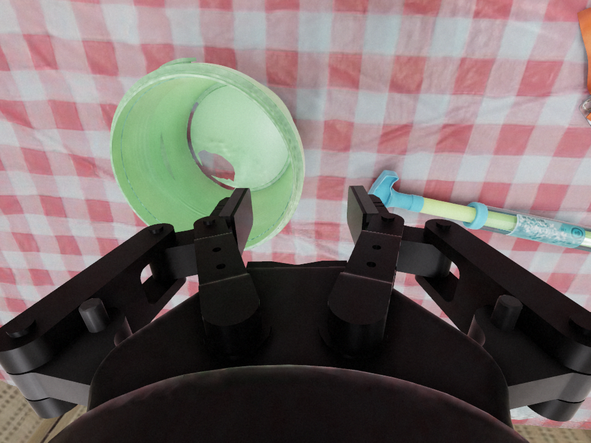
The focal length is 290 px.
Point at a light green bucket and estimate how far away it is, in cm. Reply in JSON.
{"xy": [244, 107], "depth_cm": 30.0}
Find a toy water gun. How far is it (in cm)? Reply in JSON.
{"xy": [535, 229], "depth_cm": 31.4}
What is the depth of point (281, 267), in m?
0.087
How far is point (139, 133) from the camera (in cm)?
23.4
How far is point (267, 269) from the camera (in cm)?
8.5
